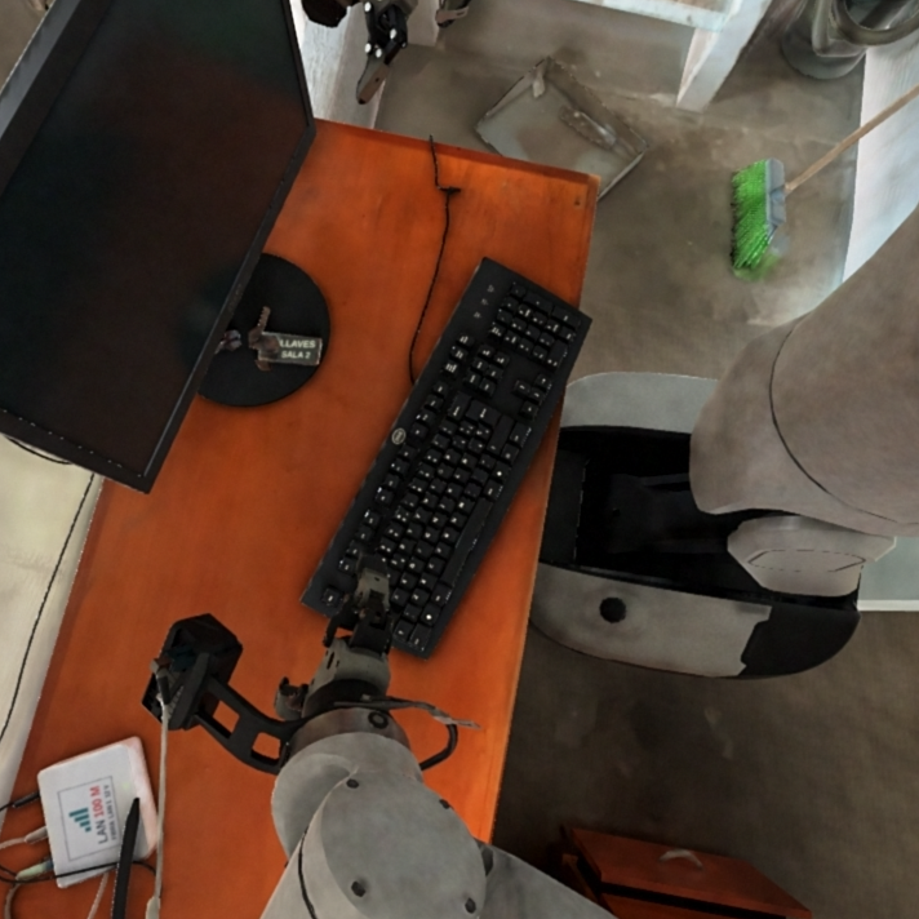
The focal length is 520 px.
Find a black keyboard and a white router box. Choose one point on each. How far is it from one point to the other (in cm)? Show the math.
Black keyboard: pixel (467, 425), depth ≈ 59.6 cm
White router box: pixel (87, 833), depth ≈ 52.2 cm
Offset in the image plane ≈ 57.6 cm
Depth offset = 59.6 - 52.2 = 7.4 cm
Total distance = √(offset in the image plane² + depth offset²) = √(57.6² + 7.4²) = 58.1 cm
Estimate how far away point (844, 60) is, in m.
1.53
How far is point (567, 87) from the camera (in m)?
1.53
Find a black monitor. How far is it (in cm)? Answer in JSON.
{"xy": [106, 134], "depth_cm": 34.3}
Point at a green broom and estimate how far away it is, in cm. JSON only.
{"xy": [759, 209], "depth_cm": 143.1}
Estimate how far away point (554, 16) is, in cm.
159.6
